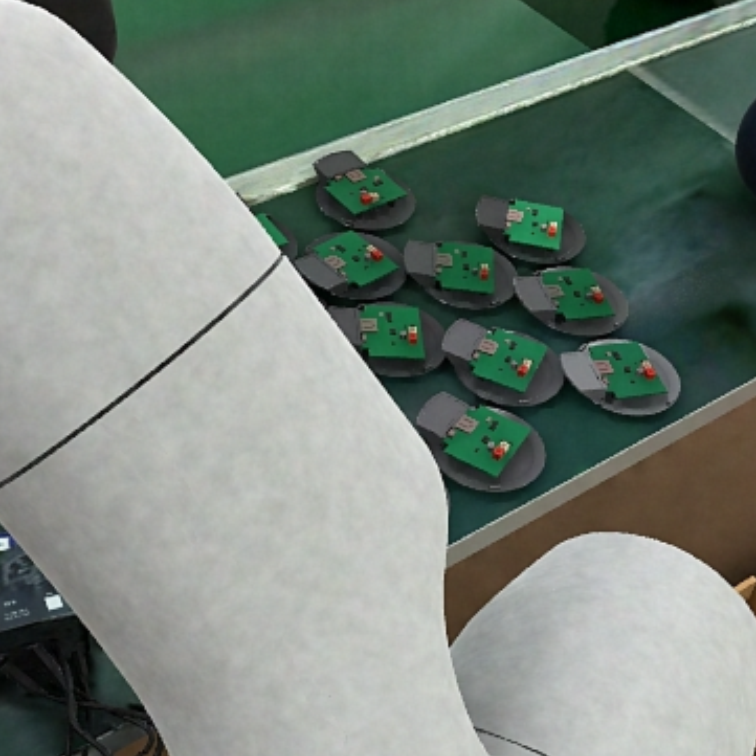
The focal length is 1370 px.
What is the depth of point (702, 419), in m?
1.107
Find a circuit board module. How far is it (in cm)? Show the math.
Location: (357, 254)
Opposite edges: (303, 252), (405, 278)
Span in pixels = sqrt((405 - 303)^2 + (278 - 252)^2) = 105 px
Real span: about 8.9 cm
Depth = focal length * real span / span in pixels = 1370 * 8.9 / 105 = 116.1 cm
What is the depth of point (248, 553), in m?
0.349
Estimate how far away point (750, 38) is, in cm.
149.1
